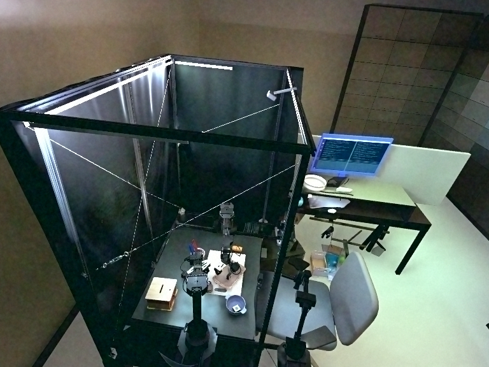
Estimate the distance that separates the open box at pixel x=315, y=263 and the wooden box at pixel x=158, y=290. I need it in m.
around 1.94 meters
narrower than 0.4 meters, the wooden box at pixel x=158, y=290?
yes
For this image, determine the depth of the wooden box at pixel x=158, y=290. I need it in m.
around 1.56 meters
